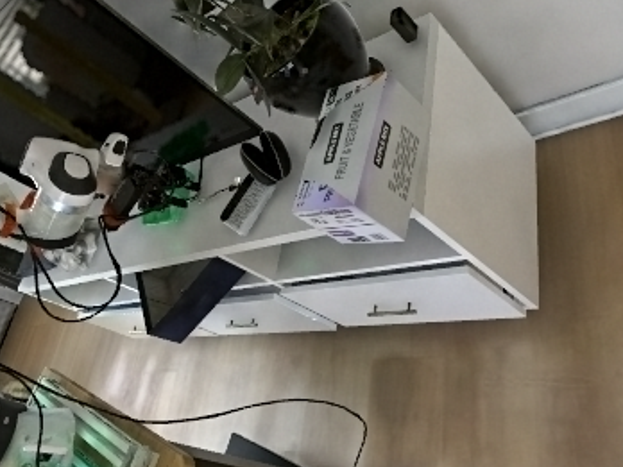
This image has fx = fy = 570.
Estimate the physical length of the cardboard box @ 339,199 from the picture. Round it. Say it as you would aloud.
twelve inches
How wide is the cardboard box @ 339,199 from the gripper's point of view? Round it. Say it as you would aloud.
seven inches
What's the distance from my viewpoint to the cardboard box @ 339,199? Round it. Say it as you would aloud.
thirty-five inches
